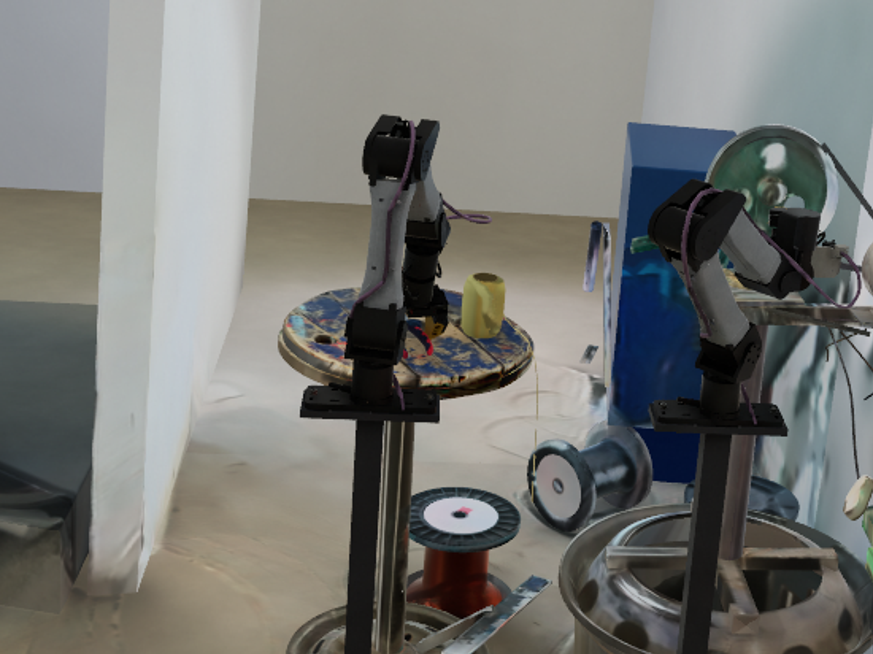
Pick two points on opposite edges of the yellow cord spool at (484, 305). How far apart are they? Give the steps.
Real span ≈ 11.8 cm
Opposite edges: (484, 273), (484, 338)
Span in the image = 338 − 273 = 65 px
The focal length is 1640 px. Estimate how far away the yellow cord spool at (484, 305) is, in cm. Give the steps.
Depth = focal length × real span / span in the image = 1640 × 11.8 / 65 = 297.7 cm
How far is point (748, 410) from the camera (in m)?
2.56
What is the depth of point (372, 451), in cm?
252.0
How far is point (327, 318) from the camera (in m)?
2.96
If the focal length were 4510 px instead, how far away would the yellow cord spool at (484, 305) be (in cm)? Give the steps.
Depth = focal length × real span / span in the image = 4510 × 11.8 / 65 = 818.7 cm
